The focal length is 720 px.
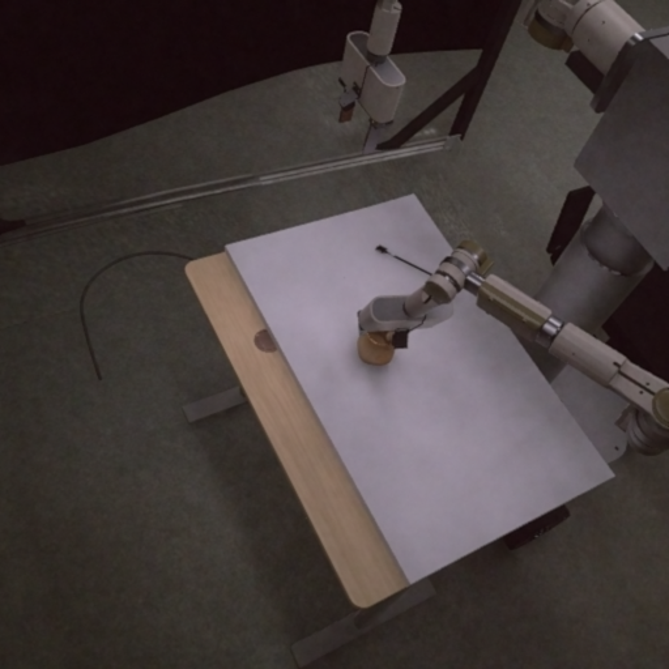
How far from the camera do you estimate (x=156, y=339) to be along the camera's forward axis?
221.1 cm

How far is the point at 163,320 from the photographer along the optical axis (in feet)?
7.390

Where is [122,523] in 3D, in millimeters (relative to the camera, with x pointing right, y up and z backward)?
(-558, -496, -1888)

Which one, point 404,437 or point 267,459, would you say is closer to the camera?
point 404,437

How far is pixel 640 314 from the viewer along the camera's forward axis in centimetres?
204.8

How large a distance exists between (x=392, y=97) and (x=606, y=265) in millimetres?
525

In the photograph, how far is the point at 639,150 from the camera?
121.1cm

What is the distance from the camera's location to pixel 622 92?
3.952 ft

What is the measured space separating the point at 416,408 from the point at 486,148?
6.157 feet

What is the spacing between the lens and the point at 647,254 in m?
1.341

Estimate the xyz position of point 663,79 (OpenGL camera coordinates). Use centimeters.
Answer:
(51.8, 40.2, -113.1)

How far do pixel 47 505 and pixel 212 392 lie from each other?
542 mm

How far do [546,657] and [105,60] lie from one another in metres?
2.266

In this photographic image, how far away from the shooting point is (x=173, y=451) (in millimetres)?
2022

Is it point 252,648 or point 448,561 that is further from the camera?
point 252,648

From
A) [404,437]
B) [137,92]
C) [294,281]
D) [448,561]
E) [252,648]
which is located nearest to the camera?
[448,561]

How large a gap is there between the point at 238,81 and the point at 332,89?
0.403 metres

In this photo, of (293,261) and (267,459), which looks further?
(267,459)

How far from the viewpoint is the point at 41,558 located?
1.804m

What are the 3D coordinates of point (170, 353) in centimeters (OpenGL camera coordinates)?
(-50.1, -5.8, -219.3)

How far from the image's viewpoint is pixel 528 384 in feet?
4.986

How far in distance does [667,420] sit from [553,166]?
223.4 cm

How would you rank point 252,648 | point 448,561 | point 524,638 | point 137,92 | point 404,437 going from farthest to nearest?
point 137,92
point 524,638
point 252,648
point 404,437
point 448,561
